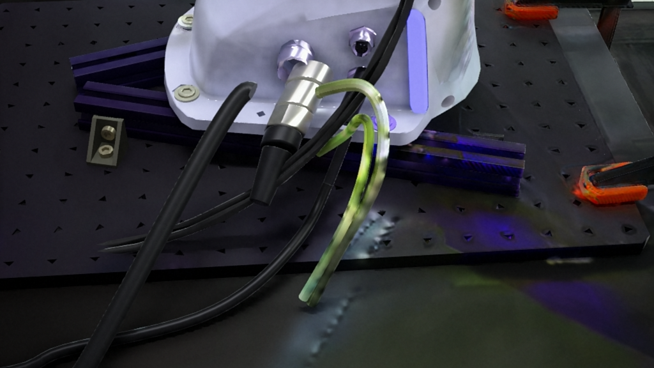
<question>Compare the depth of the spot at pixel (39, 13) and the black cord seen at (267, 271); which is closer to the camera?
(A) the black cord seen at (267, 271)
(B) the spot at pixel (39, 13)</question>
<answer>A</answer>
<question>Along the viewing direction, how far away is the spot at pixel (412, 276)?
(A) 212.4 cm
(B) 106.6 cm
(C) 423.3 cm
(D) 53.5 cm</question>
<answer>D</answer>
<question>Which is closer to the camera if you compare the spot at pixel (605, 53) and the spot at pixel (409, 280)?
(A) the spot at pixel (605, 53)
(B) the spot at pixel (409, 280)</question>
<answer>B</answer>
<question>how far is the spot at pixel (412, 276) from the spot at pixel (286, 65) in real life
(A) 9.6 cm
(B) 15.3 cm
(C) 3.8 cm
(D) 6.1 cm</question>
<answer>B</answer>
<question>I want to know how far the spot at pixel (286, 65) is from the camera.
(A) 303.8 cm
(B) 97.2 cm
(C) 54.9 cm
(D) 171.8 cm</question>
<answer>C</answer>
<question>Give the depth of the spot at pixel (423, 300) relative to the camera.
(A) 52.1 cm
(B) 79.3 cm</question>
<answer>A</answer>
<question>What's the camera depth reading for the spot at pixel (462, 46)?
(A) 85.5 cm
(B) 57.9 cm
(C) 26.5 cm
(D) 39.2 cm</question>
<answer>B</answer>
